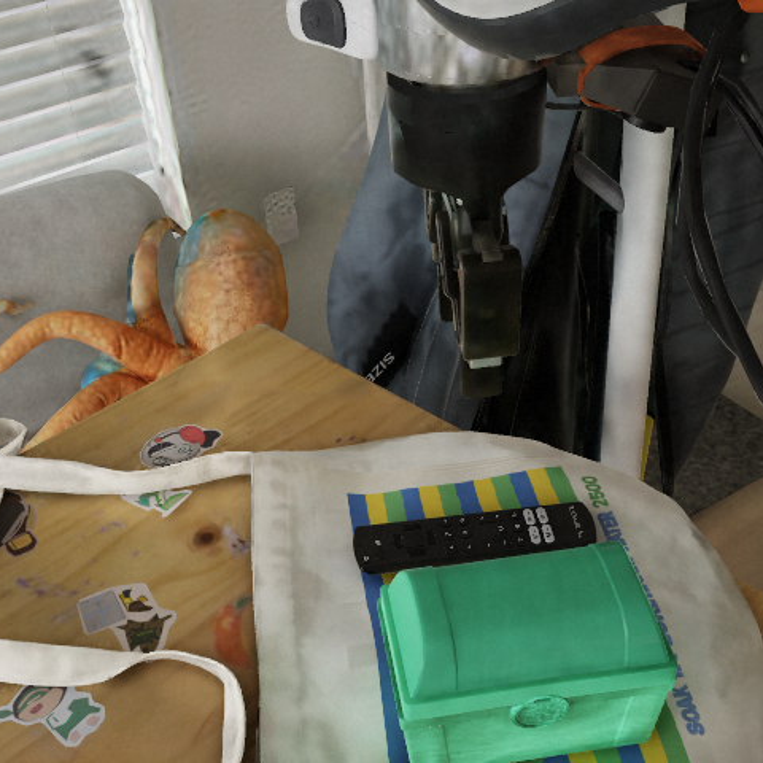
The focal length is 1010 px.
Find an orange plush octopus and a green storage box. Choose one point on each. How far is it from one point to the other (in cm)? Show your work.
Orange plush octopus: pixel (209, 280), depth ≈ 149.3 cm
Green storage box: pixel (595, 685), depth ≈ 49.2 cm
Difference in the image plane ≈ 44.6 cm
Depth difference = 149.3 − 49.2 = 100.1 cm
Total distance = √(difference in the image plane² + depth difference²) = √(44.6² + 100.1²) = 109.6 cm
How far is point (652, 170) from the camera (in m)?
0.808
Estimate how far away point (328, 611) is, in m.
0.630
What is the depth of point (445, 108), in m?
0.449
